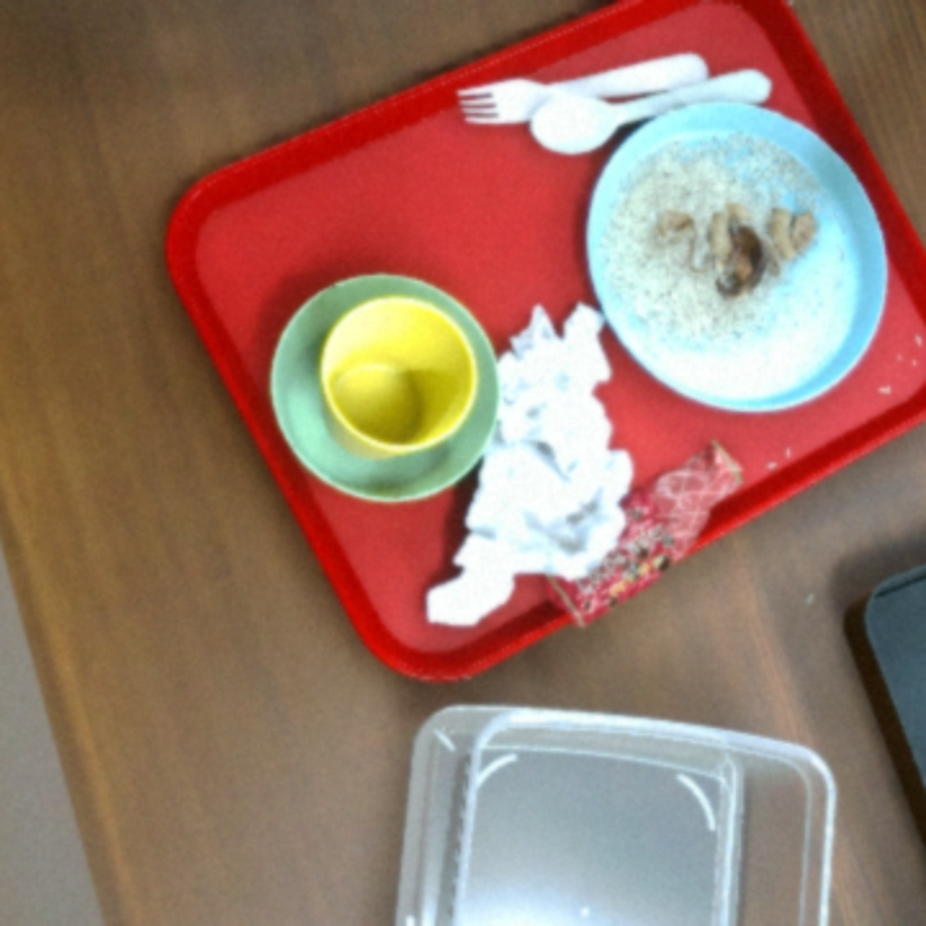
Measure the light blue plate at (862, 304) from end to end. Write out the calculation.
Real size ≈ 18.6 cm
Edges: (623, 144), (849, 370)
Size in the image = √((849 − 623)² + (370 − 144)²) = 320 px
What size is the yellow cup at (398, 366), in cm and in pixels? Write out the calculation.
Real size ≈ 8.0 cm
Edges: (398, 298), (398, 455)
Size in the image = 455 − 298 = 157 px
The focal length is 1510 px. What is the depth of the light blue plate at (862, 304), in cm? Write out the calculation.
Distance = focal length × real size ÷ size in the image = 1510 × 18.6 ÷ 320 = 87.8 cm
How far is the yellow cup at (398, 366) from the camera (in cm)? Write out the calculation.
Distance = focal length × real size ÷ size in the image = 1510 × 8.0 ÷ 157 = 76.9 cm
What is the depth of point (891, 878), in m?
0.853
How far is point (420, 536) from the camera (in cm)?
81.3
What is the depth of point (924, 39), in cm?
96.0
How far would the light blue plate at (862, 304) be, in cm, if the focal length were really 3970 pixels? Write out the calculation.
Distance = focal length × real size ÷ size in the image = 3970 × 18.6 ÷ 320 = 230.8 cm
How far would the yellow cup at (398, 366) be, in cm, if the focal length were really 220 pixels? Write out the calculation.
Distance = focal length × real size ÷ size in the image = 220 × 8.0 ÷ 157 = 11.2 cm
